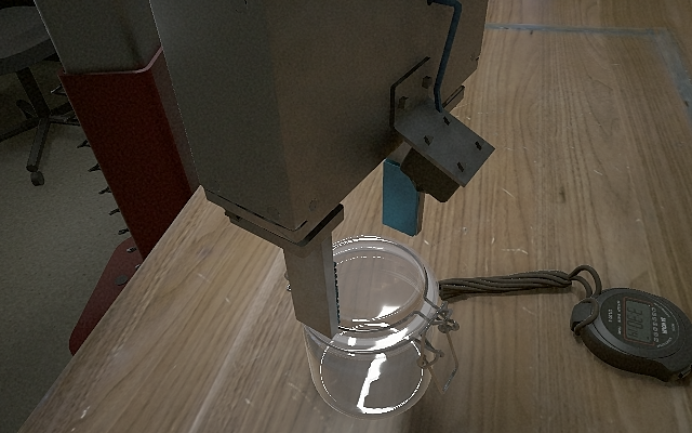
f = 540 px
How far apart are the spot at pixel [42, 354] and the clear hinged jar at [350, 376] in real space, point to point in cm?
145.4 cm
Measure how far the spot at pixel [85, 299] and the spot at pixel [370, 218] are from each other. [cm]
140.3 cm
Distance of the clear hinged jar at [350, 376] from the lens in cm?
29.4 cm
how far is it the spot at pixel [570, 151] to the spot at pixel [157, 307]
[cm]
39.8 cm
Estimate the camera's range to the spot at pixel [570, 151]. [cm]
51.8 cm
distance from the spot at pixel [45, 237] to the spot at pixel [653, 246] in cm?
188.4 cm
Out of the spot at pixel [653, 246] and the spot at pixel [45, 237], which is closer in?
the spot at pixel [653, 246]
